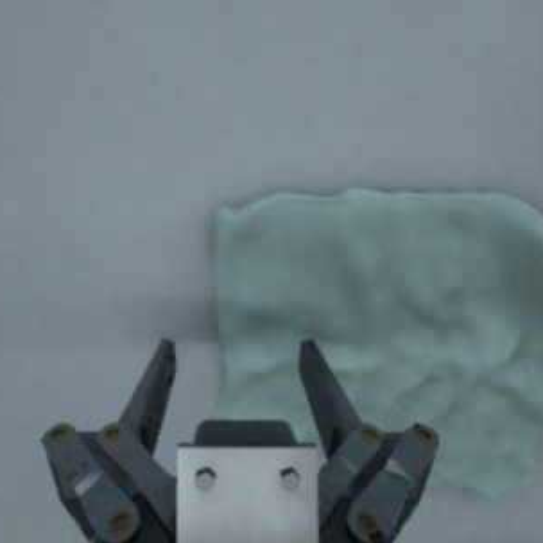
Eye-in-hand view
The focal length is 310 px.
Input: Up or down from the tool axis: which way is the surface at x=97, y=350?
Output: Down.
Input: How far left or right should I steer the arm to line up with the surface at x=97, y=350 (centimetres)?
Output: 9.7cm left.
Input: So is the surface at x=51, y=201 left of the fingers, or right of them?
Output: Left.
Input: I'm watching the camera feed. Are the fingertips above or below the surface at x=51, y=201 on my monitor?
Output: Below.
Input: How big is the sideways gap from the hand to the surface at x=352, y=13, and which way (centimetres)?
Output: 5.4cm right.
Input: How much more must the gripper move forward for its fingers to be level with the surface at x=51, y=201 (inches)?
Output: Approx. 0.7in.
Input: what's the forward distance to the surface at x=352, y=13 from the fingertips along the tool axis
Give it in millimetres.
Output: Approx. 18mm.
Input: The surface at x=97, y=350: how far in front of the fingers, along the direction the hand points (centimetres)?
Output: Approx. 1.6cm.
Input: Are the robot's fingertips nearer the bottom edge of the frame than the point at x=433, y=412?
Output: No.
